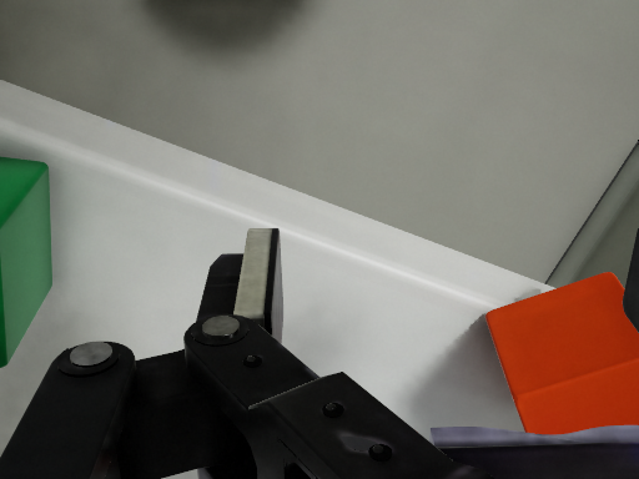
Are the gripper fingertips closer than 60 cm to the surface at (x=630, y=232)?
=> yes
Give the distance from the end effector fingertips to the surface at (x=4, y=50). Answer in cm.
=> 35.6 cm
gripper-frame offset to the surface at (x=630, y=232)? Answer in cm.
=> right 16.2 cm, down 11.7 cm, forward 26.3 cm
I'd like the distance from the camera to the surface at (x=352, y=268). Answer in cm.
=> 27.3 cm
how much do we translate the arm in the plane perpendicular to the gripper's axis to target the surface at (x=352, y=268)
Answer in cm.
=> left 1.6 cm, down 5.2 cm
